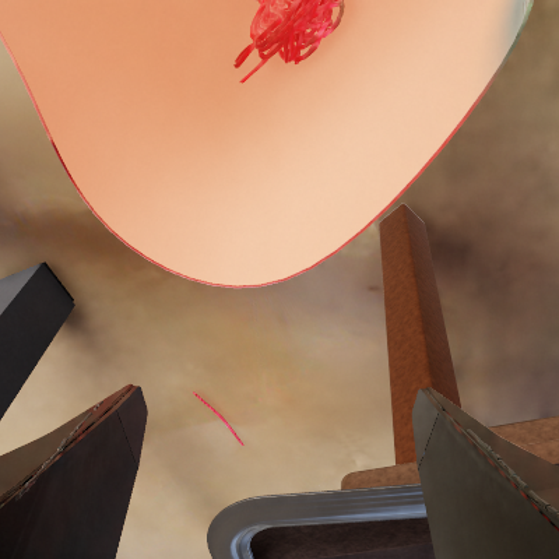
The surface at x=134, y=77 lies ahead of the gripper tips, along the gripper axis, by 186 millimeters.
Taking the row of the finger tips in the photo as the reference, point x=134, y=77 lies above it.
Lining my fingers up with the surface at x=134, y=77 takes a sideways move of 74 millimeters to the left.
